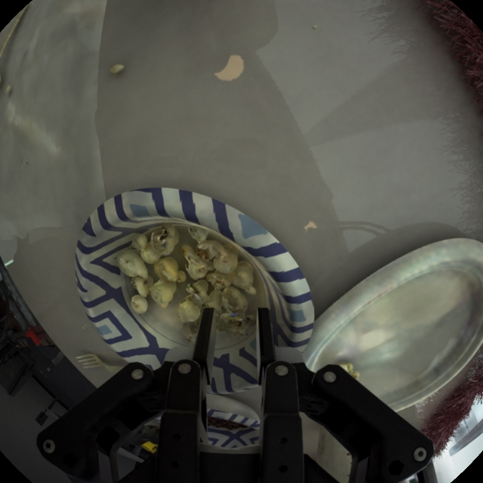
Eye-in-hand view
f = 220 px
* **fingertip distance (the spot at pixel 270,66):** 14.1 centimeters
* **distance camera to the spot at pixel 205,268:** 12.2 centimeters
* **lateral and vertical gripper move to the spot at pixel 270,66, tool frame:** right by 1.8 centimeters and up by 13.8 centimeters
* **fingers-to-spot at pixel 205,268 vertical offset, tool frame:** up by 2.7 centimeters
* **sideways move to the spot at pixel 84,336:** left by 18.7 centimeters
